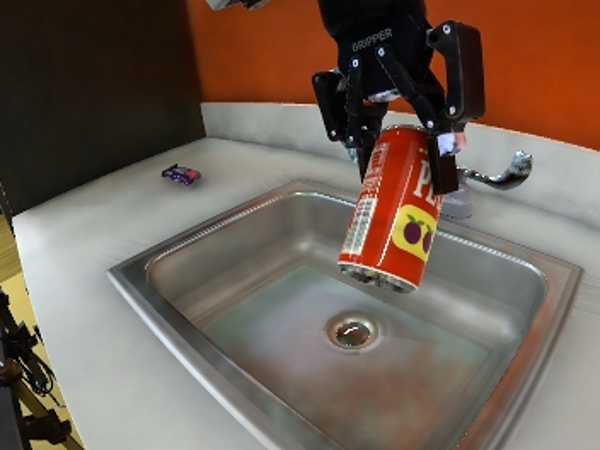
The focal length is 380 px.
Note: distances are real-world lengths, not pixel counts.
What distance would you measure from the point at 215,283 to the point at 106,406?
11.78 inches

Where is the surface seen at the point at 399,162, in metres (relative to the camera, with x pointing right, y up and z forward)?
(0.063, 0.040, 0.233)

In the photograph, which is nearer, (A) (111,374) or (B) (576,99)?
(A) (111,374)

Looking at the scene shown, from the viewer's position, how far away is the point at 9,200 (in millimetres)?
737

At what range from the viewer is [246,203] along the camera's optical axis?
1.959 feet

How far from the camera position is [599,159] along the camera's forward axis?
0.395 metres

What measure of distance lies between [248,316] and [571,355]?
0.411 m

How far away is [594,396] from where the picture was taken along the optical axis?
0.705 feet

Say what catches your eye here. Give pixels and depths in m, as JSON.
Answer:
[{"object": "red can", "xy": [379, 251], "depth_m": 0.221}, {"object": "faucet handle", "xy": [501, 181], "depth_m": 0.422}]

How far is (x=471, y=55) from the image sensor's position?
190 millimetres

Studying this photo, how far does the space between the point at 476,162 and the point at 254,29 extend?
56.2cm

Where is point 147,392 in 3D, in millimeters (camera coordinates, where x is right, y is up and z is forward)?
(-127, -139, 278)

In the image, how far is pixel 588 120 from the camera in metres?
0.396

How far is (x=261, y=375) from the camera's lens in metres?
0.423

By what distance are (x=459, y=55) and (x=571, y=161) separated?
1.220 ft

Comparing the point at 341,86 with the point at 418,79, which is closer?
the point at 418,79

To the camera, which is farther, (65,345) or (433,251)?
(433,251)

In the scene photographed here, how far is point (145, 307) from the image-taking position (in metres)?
0.382
